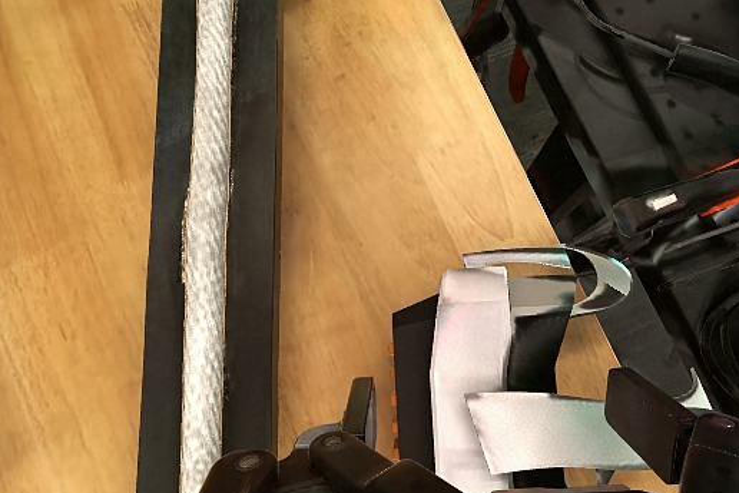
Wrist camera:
Prompt: The white rope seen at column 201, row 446 is on the left or the right of the end effector?
[A] right [B] left
Response: [B] left

Prompt: How far is the white rope in front of your fingers, counting only the direction they point?
[A] 39 millimeters [B] 19 millimeters [C] 173 millimeters [D] 83 millimeters
Response: [A] 39 millimeters

Prompt: Using the camera on my hand, how far up or down is the straight black board seen at column 245, row 391 from where I point?
[A] 32 millimeters down [B] 32 millimeters up
Response: [A] 32 millimeters down

Prompt: How far left or right should I steer the arm to line up with the straight black board seen at column 245, row 391?
[A] 115 millimeters right [B] 115 millimeters left
Response: [B] 115 millimeters left

Prompt: How should I move — left/right, up/down — so the gripper aims at the white strapped gear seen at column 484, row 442?
[A] 4 millimeters right; 36 millimeters down [B] 4 millimeters right; 36 millimeters up
Response: [A] 4 millimeters right; 36 millimeters down

Prompt: Along the approach vector, what's the offset from the TCP to the straight black board seen at column 245, row 391?
[A] 127 millimeters [B] 61 millimeters [C] 30 millimeters
Response: [B] 61 millimeters

Prompt: By how much, and which way, is the surface at column 5, row 300 off to the side of the gripper?
[A] 295 millimeters left [B] 295 millimeters right
Response: [A] 295 millimeters left

